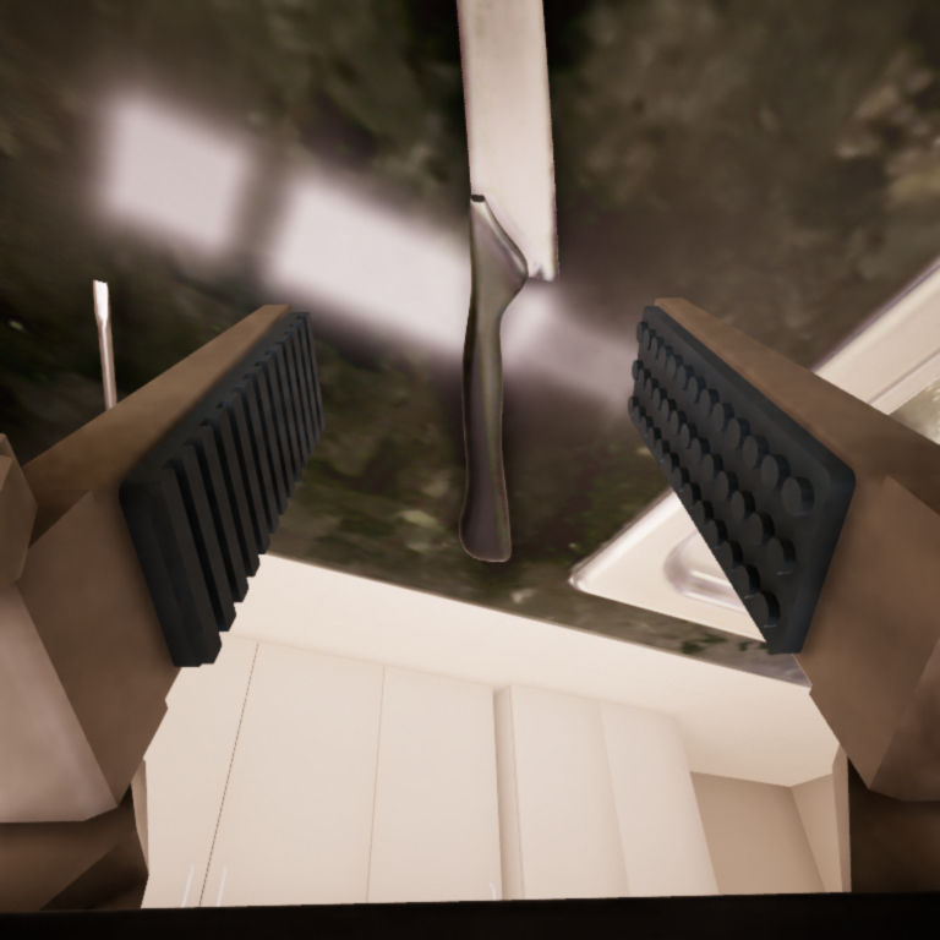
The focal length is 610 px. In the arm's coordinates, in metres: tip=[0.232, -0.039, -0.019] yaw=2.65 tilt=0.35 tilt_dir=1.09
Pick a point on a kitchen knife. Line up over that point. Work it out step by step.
Kitchen knife: pixel (511, 111)
Going straight down, the gripper lands at: (467, 202)
Gap right in the picture ≈ 0.009 m
Gap up in the picture ≈ 0.019 m
Picture right, in the arm's axes = (cos(yaw), sin(yaw)) = (cos(2.65), sin(2.65)) = (-0.882, 0.472)
Picture up, in the arm's axes = (-sin(yaw), cos(yaw)) = (-0.472, -0.882)
Move = gap right × picture right + gap up × picture up = 0.009 × (-0.882, 0.472) + 0.019 × (-0.472, -0.882) = (-0.017, -0.013) m
Target = tip + move = (0.232, -0.039) + (-0.017, -0.013) = (0.215, -0.052) m
Length of the move = √((-0.017)² + (-0.013)²) = 0.021 m
Lined up before the move (within 0.02 m)? 0.021 ≥ 0.02, so no
